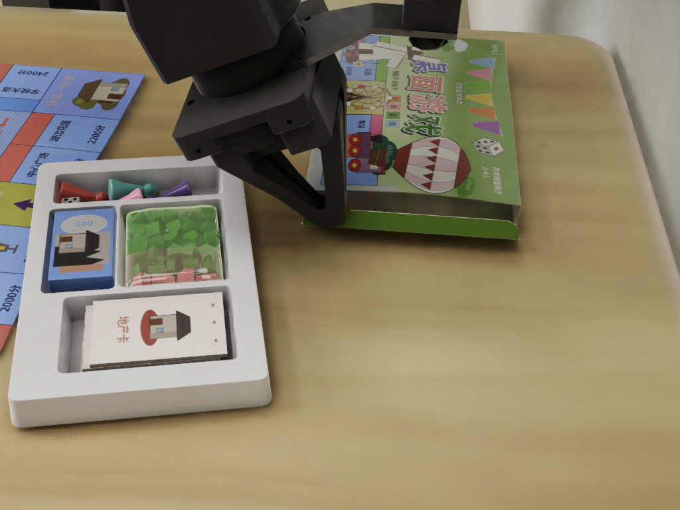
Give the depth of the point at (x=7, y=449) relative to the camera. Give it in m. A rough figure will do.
~0.43 m
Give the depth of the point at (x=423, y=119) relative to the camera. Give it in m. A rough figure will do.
~0.59 m
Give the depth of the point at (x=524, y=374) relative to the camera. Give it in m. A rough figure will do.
~0.47 m
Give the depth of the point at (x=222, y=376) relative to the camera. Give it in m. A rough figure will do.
~0.44 m
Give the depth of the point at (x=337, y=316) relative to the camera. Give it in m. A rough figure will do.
~0.50 m
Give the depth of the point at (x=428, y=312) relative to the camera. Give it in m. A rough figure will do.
~0.50 m
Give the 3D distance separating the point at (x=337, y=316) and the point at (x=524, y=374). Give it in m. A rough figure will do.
~0.10 m
